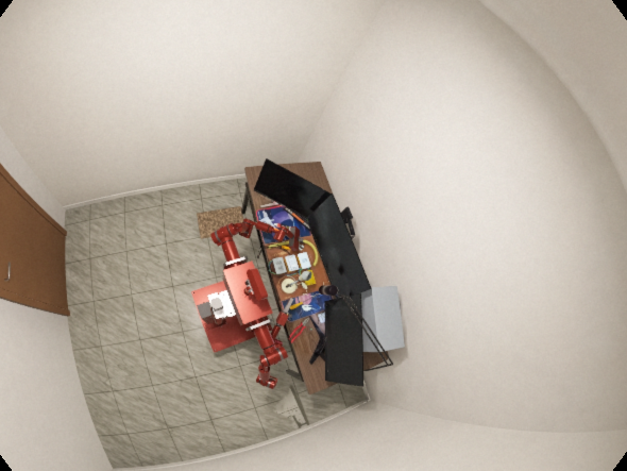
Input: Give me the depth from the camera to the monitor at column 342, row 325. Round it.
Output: 164 cm
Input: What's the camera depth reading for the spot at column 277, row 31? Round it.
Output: 137 cm
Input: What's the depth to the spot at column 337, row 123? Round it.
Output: 216 cm
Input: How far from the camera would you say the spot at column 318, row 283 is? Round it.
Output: 199 cm
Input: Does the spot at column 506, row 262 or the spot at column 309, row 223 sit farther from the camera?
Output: The spot at column 309, row 223
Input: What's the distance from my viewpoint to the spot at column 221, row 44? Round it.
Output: 132 cm
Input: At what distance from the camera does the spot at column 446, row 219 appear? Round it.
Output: 136 cm
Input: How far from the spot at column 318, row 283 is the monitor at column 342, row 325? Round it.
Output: 44 cm
